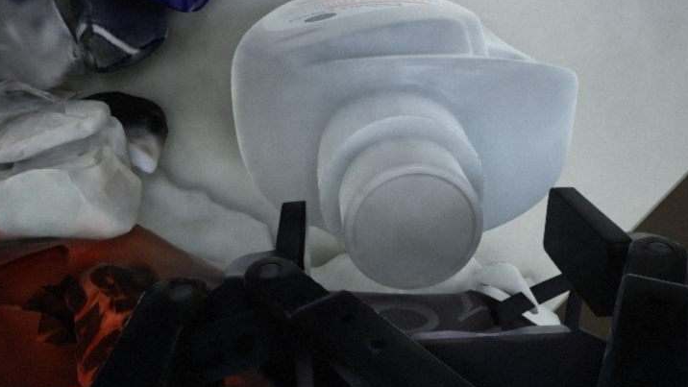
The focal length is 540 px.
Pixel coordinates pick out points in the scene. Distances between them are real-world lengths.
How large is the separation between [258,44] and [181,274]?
14.7 centimetres

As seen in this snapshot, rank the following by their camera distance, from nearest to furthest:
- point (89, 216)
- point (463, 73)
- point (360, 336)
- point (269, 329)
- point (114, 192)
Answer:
1. point (360, 336)
2. point (269, 329)
3. point (463, 73)
4. point (89, 216)
5. point (114, 192)

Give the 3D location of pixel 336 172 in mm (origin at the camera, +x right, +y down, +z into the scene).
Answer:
(-2, -7, 180)

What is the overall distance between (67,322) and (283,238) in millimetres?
206

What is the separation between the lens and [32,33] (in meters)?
0.385

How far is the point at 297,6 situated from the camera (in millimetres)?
333

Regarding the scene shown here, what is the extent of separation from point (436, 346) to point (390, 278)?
0.071 m

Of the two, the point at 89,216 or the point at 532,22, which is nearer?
the point at 89,216

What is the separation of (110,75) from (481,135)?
33.2 cm

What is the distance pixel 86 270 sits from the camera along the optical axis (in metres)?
0.274

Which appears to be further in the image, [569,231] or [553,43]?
[553,43]

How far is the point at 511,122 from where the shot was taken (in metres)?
0.216

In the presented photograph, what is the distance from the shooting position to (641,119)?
1.525 ft

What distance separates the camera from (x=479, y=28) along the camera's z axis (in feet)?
0.936

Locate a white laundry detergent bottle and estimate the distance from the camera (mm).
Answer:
(385, 74), 200 mm

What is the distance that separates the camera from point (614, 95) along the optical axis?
0.456m

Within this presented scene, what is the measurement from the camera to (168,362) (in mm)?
95

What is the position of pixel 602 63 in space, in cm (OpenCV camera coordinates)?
(21.2, -10.6, 44.5)
